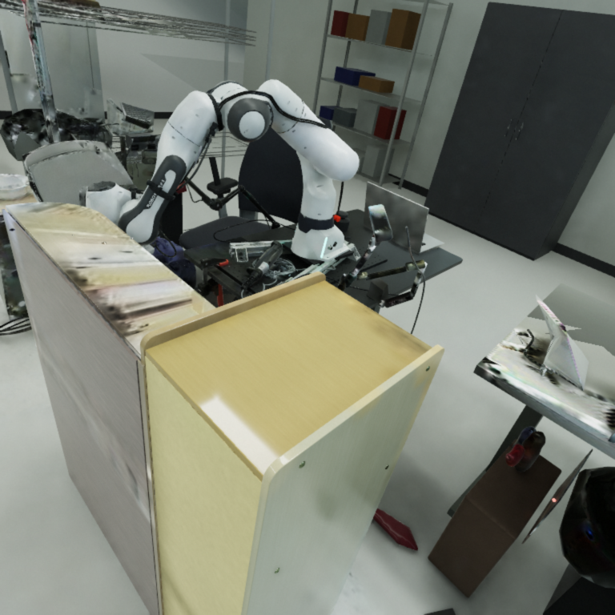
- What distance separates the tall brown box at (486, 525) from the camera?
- 1212 mm
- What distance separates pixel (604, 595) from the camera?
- 1179 mm
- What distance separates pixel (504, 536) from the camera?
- 1176 mm
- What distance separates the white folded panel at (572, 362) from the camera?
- 1049 mm
